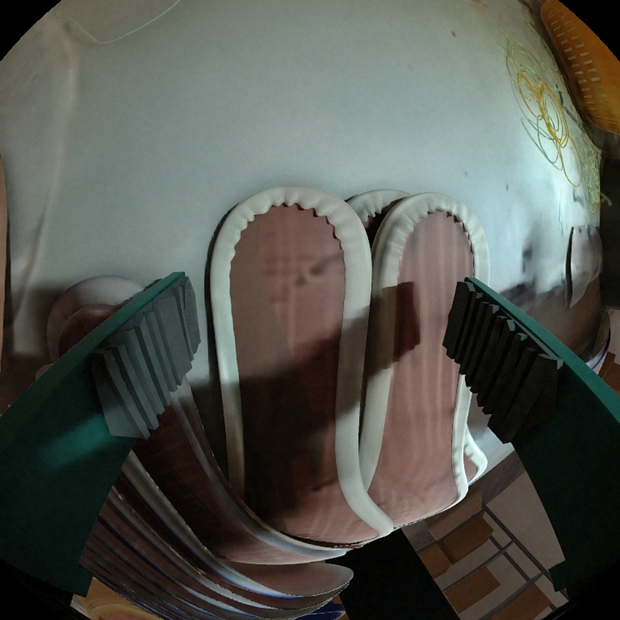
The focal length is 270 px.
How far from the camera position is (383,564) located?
0.923ft

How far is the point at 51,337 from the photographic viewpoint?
8.0 centimetres

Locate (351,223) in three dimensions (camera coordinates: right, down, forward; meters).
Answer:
(0.014, -0.029, 0.088)

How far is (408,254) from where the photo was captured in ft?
0.303

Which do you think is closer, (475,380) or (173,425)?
(475,380)

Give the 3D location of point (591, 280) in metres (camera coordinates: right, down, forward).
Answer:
(0.290, -0.030, 0.174)

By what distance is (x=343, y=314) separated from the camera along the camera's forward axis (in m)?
0.091

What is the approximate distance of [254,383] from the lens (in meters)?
0.095

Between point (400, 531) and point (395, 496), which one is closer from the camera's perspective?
point (395, 496)

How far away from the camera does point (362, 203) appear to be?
0.094m

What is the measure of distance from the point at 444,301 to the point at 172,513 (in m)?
0.136

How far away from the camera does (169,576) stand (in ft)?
0.258

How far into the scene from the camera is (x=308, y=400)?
94mm

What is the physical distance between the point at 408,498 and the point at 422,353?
0.262 feet

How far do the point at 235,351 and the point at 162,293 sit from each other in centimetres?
3.9

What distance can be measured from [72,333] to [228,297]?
2.56 inches

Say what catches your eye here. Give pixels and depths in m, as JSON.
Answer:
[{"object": "pink insole", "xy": [294, 290], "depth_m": 0.090}, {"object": "crumpled scrap", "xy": [588, 242], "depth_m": 0.154}]

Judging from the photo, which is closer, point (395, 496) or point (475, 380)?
point (475, 380)
